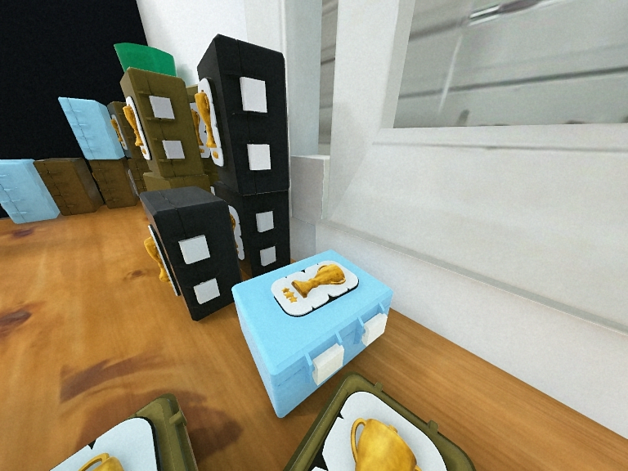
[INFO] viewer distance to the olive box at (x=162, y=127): 24.6 centimetres
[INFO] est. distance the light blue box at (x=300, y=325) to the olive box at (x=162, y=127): 29.5 centimetres
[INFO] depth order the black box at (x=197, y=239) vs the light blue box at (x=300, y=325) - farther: The black box
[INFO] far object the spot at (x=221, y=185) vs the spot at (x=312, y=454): The spot at (x=221, y=185)
